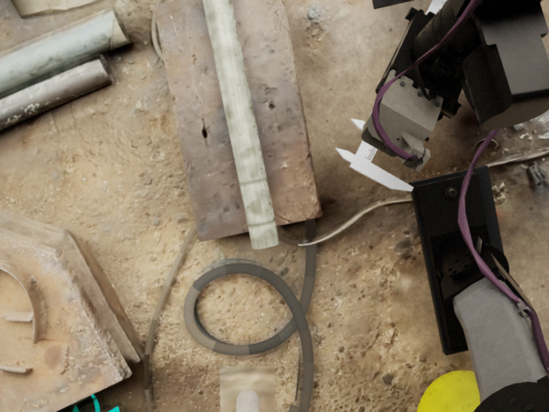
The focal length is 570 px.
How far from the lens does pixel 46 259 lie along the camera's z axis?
0.68 metres

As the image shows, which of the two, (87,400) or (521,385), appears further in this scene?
(87,400)

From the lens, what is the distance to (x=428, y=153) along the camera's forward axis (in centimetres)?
52.0

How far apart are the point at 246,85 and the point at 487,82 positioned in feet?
0.93

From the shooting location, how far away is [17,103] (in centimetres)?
69.8

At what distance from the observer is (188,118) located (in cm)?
67.7

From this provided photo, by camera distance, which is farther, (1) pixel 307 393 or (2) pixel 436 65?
(1) pixel 307 393

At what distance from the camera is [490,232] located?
0.71m

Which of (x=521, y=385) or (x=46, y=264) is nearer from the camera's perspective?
(x=521, y=385)

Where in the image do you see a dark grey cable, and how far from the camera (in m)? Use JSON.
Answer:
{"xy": [298, 323], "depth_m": 0.747}

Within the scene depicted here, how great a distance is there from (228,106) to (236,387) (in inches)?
15.10

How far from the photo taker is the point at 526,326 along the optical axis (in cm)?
48.4

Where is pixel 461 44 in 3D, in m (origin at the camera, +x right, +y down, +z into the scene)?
(0.163, -0.141, 0.497)

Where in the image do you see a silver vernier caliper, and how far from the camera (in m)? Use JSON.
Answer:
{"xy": [363, 164], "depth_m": 0.652}

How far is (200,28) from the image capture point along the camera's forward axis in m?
0.67

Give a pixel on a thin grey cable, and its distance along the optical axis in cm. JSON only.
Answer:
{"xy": [161, 297], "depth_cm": 76.0}

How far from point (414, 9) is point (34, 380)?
0.61 meters

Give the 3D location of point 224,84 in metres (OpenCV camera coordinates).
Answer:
(-0.057, -0.138, 0.647)

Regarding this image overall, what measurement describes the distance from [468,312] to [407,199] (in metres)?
0.24

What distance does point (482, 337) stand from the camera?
1.607ft
